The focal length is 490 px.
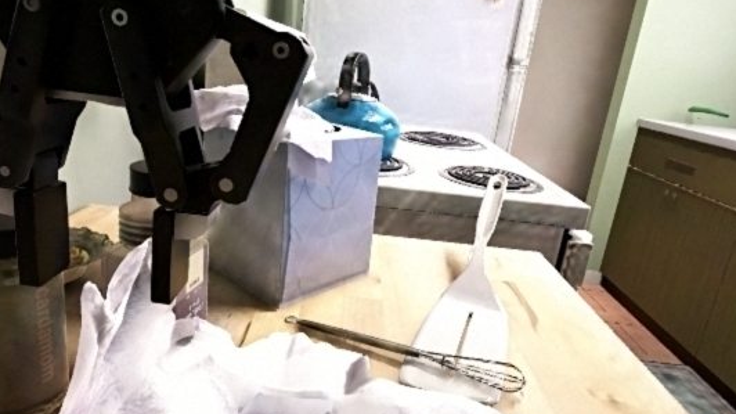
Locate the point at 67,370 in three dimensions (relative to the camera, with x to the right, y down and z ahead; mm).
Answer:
(-165, 89, 262)

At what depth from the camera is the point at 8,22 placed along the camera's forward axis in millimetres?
147

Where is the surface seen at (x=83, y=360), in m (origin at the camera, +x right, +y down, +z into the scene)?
(-0.103, 0.056, 0.174)

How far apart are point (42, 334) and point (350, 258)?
24.9 cm

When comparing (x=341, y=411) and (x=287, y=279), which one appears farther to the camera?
(x=287, y=279)

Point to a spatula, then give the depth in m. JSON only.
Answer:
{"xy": [457, 305], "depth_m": 0.424}

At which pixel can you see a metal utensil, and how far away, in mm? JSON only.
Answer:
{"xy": [368, 339], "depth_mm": 344}

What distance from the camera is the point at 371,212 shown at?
0.443m

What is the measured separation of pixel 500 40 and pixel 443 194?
91.8cm

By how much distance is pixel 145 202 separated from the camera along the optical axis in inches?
10.80

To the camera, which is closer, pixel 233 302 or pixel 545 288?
pixel 233 302

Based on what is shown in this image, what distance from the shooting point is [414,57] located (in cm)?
151.4

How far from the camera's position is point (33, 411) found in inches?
9.60

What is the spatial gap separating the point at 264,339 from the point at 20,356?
131 millimetres

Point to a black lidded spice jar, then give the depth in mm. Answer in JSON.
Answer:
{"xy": [26, 370], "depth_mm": 235}

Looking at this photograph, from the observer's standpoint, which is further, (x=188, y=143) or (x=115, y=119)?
(x=115, y=119)

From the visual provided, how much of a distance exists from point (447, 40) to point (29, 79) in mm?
1475

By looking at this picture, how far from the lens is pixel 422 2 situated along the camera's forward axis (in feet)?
4.814

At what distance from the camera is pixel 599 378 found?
0.353 metres

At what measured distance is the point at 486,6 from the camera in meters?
1.475
